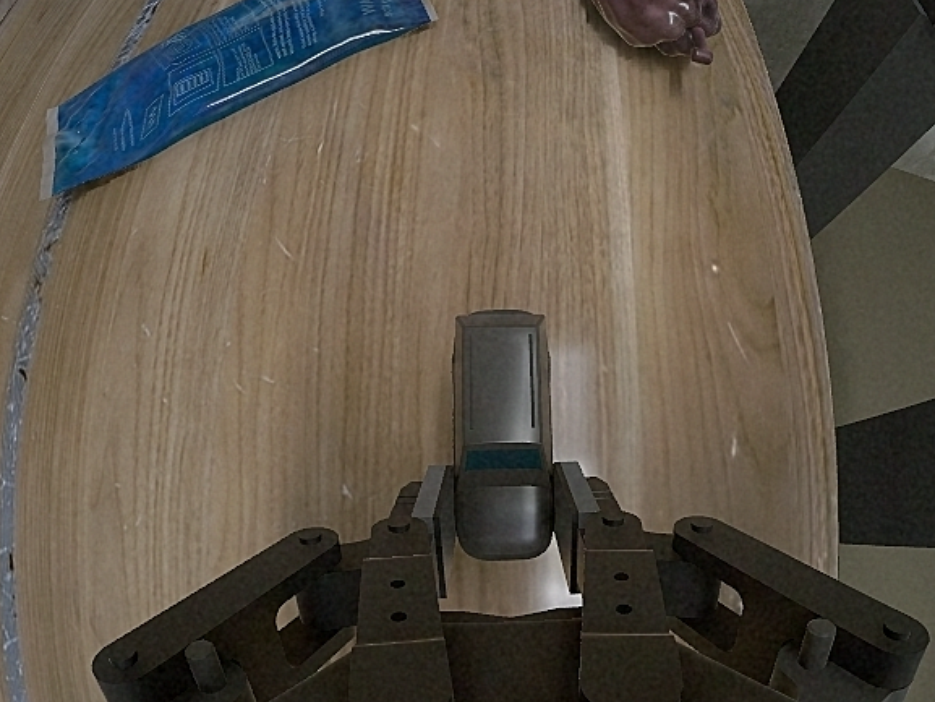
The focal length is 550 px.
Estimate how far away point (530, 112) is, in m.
0.280
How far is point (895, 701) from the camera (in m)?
0.064
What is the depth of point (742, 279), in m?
0.266
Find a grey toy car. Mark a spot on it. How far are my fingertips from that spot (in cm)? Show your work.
Where the fingertips would meet: pixel (504, 503), depth ≈ 15.2 cm
Grey toy car: pixel (504, 406), depth ≈ 14.8 cm
Forward = object depth - fingertip depth = 14.8 - 15.2 = -0.4 cm
Right of the fingertips ≈ 0.0 cm
Down from the fingertips ≈ -2.7 cm
Distance = sqrt(forward^2 + right^2 + down^2) = sqrt((-0.4)^2 + 0.0^2 + (-2.7)^2) = 2.7 cm
